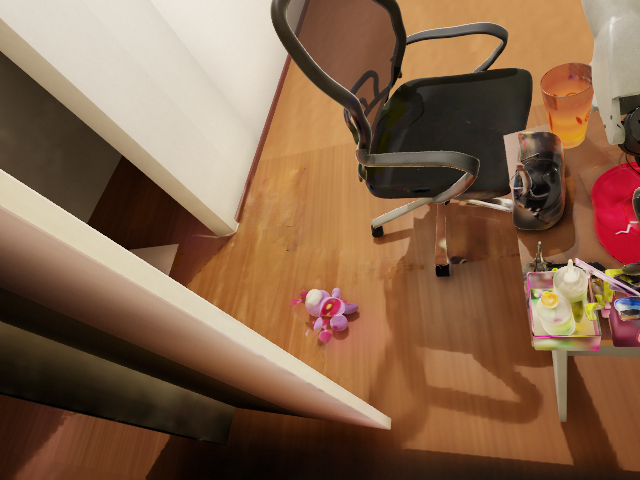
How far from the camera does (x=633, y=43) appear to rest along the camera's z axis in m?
0.613

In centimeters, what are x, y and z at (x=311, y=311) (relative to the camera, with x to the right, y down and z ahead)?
(-3.3, 27.4, 169.1)

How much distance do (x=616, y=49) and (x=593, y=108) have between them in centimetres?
84.9

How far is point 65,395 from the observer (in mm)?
1097

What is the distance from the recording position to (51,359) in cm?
107.3

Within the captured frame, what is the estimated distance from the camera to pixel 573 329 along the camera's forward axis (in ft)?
2.202

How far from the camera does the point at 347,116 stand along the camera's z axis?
133.7 centimetres

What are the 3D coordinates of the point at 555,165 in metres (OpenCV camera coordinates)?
(0.411, -0.130, 0.771)

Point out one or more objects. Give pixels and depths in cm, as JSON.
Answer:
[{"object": "dark glossy case", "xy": [537, 189], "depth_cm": 75.4}, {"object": "purple plush toy", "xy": [315, 306], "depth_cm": 167.9}, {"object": "glue bottle", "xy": [573, 277], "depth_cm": 61.3}, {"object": "black office chair", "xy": [437, 135], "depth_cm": 132.9}, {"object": "tall orange printed cup", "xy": [565, 108], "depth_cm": 76.1}]

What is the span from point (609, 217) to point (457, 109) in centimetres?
70.9

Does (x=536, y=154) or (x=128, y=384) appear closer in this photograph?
(x=536, y=154)

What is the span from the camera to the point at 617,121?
62.6cm

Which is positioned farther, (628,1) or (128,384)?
(128,384)

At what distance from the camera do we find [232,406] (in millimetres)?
1680

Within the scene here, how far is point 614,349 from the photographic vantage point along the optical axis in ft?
2.923

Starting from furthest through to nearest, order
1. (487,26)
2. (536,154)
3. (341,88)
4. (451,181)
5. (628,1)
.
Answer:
1. (487,26)
2. (451,181)
3. (341,88)
4. (536,154)
5. (628,1)

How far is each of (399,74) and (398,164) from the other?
515 mm

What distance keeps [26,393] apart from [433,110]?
4.389 ft
